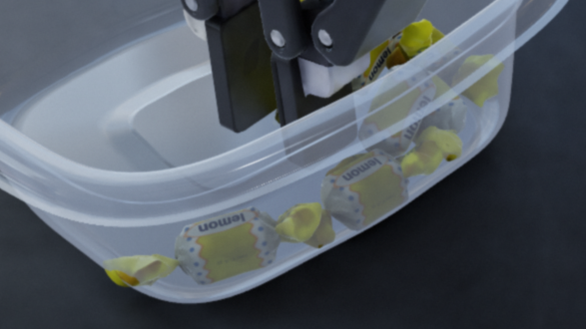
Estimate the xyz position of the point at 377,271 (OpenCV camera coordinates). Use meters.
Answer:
(0.022, 0.028, 0.357)

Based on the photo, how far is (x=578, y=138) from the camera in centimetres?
39.2

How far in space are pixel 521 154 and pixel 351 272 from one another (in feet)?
0.216

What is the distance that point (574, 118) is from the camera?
39.9cm

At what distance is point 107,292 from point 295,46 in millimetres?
81

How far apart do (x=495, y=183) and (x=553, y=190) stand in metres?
0.016

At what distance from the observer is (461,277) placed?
35.3 centimetres

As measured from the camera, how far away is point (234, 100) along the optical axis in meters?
0.389

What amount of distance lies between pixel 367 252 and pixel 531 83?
87mm

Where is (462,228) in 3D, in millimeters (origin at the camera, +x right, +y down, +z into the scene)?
(45, 17, 367)

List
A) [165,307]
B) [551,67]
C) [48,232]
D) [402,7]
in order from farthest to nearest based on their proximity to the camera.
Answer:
[551,67] > [48,232] > [165,307] > [402,7]

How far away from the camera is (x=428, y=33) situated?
375 millimetres

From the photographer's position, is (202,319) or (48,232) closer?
(202,319)

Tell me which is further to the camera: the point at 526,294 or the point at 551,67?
the point at 551,67

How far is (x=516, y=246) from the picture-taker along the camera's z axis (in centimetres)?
36.0

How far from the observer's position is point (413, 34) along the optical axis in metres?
0.373

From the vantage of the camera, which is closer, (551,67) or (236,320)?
(236,320)

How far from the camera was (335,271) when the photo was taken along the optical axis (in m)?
0.358

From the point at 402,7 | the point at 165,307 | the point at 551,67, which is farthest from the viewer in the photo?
the point at 551,67

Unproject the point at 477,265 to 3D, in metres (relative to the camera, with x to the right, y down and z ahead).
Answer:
(0.047, 0.026, 0.356)

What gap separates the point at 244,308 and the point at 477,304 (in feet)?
0.193

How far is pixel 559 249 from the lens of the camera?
0.358 m

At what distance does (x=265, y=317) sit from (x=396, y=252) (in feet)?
0.132
